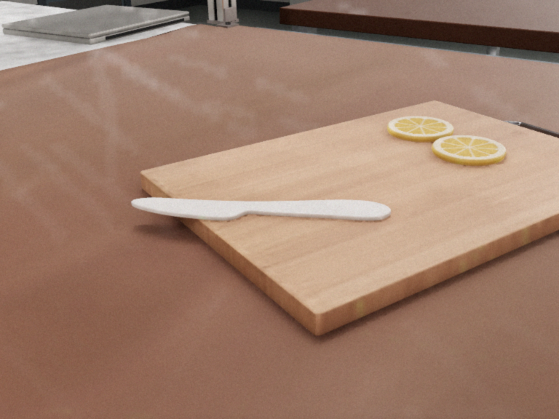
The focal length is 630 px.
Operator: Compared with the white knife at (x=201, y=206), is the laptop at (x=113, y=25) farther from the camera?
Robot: yes
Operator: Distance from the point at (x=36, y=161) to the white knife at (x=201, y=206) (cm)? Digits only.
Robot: 21.5
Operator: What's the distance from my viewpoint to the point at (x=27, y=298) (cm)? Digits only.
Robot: 36.6
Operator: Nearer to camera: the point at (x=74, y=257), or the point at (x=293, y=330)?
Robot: point at (x=293, y=330)
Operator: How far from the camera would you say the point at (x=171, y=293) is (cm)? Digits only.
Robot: 36.8
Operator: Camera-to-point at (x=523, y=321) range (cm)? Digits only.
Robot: 33.7
